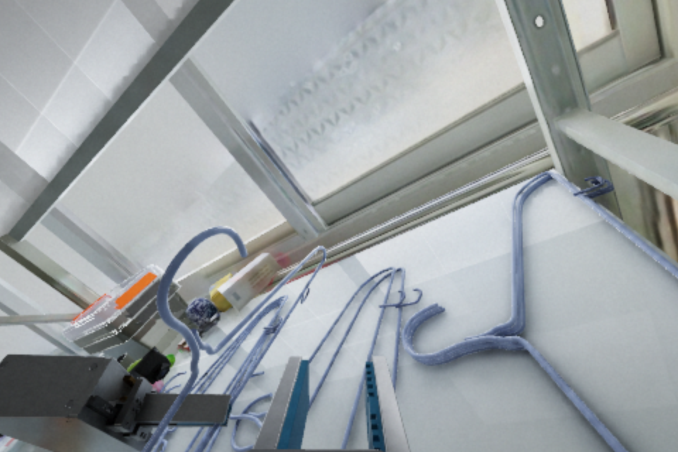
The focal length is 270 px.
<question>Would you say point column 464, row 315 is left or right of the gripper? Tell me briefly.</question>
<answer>From what I can see, right.</answer>
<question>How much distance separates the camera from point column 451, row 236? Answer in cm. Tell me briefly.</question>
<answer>Approximately 41.4 centimeters.</answer>
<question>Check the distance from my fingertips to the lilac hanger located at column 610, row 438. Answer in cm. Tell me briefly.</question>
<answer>Around 17.6 centimeters, I'd say.</answer>
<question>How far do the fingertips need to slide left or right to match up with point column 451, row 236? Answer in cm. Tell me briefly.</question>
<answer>Something like 16.1 centimeters to the right.</answer>
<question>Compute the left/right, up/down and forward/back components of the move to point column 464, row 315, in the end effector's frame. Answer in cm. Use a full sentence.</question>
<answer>Shift 13.1 centimeters to the right, 5.1 centimeters down and 17.2 centimeters forward.</answer>
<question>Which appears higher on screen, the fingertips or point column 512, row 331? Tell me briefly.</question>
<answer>In the photo, point column 512, row 331 appears higher than the fingertips.</answer>
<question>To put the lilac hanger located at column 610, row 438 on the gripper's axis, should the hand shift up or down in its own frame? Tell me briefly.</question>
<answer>You'd move down.</answer>
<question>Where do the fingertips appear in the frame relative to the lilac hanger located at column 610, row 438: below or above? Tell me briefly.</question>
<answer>In the frame, the fingertips are above the lilac hanger located at column 610, row 438.</answer>
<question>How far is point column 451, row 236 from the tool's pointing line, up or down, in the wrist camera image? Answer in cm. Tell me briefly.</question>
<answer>That's 1.6 centimeters up, gripper frame.</answer>
